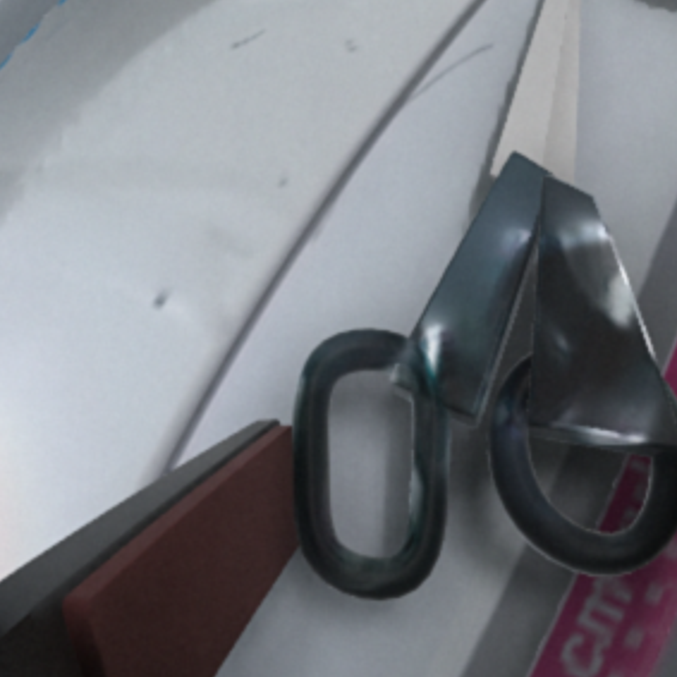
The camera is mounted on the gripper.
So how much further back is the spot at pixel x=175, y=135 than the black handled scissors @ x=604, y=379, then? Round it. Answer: roughly 9 cm
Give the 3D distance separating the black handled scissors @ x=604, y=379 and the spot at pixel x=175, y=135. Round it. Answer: roughly 15 cm
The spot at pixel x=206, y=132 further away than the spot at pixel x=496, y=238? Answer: yes
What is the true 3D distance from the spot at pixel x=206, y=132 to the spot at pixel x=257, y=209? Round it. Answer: roughly 4 cm
